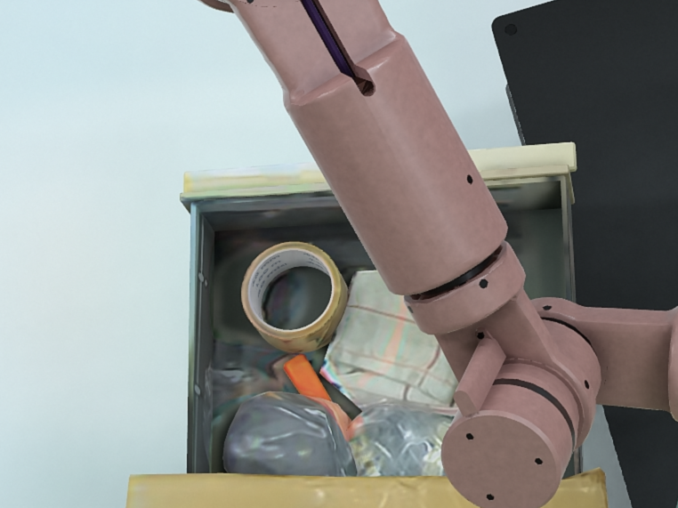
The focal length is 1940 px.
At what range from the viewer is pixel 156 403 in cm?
230.5

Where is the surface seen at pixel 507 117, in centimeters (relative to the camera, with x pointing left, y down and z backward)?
(-20.4, -16.5, -234.1)

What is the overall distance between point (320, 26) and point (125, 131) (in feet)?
4.743

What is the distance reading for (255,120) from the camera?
2.397 meters

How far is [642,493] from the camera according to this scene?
6.053ft

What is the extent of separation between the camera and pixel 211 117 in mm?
2409

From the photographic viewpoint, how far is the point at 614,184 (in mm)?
1945

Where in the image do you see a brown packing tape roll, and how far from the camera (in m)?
(262,267), 1.761 m

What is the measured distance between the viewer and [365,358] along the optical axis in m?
1.744

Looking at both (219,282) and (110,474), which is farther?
(110,474)

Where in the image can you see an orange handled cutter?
(302, 375)

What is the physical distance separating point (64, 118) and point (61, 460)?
0.440 metres

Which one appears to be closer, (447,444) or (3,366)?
(447,444)

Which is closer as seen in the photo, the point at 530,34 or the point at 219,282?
the point at 219,282

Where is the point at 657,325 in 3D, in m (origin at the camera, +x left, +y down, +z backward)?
(-0.177, 0.040, -1.079)

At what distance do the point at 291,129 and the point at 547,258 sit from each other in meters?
0.690

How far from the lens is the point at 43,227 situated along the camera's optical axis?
2.405 metres

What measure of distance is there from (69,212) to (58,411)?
25.4 cm

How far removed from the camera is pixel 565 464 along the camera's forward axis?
3.350 ft
